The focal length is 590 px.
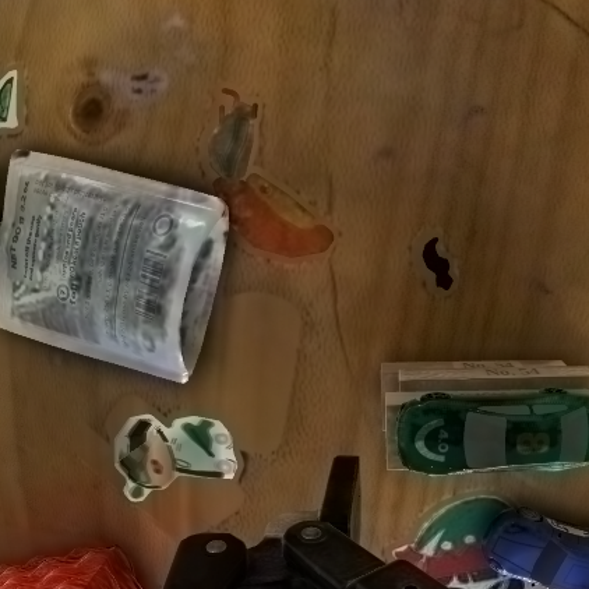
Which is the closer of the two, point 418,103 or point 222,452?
point 418,103

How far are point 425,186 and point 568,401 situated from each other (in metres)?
0.10

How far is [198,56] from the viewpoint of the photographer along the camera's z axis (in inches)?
8.99

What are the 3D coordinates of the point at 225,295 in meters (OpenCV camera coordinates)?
(-0.028, 0.000, 0.242)

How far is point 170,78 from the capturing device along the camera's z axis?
0.23 m

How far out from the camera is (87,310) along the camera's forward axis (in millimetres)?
234

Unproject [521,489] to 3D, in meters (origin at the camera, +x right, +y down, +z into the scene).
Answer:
(0.099, 0.085, 0.235)

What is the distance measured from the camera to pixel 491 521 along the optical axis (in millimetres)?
235

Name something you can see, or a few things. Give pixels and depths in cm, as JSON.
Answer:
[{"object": "blue toy car", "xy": [579, 564], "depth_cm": 21.1}, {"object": "wooden block", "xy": [455, 380], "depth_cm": 20.3}]

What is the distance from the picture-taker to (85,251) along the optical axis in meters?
0.23

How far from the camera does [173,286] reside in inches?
8.33

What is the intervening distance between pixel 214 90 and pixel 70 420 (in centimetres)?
16.1

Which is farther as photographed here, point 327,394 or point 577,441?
point 327,394

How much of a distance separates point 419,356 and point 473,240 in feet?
0.17

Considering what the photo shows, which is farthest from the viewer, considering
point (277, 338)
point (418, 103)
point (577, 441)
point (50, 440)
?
point (50, 440)

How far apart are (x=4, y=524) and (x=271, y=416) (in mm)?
172

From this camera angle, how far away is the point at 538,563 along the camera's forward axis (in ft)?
0.71

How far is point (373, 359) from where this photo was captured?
9.30 inches
